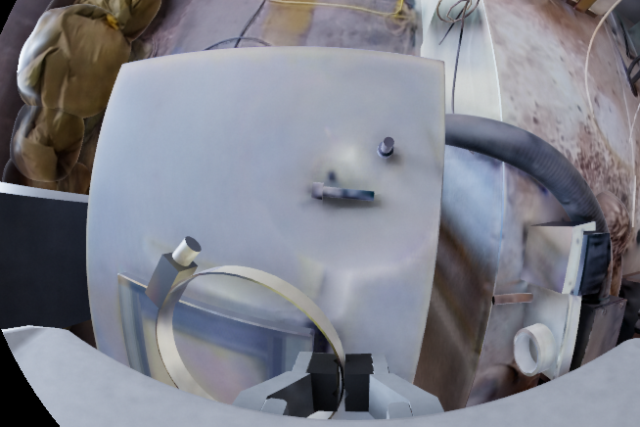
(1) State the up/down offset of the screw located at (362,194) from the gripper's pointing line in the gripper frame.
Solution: 2.8 in up
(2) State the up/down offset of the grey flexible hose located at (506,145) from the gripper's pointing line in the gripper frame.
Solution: 5.5 in up
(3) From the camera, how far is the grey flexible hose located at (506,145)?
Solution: 11.3 in
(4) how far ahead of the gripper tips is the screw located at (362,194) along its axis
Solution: 1.3 in
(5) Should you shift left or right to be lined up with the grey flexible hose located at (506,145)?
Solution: right
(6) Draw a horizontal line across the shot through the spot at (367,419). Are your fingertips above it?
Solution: yes
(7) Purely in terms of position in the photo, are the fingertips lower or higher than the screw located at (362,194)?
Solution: lower
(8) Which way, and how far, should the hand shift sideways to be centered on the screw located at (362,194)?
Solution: 0.3 in right
